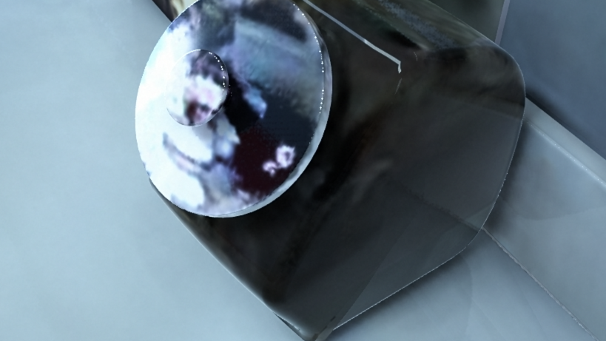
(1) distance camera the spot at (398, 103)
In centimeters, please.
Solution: 45.2
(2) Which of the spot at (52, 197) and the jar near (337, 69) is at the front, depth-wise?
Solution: jar near (337, 69)
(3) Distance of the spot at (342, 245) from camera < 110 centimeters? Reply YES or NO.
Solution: YES
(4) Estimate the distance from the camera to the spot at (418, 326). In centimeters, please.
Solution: 56.0
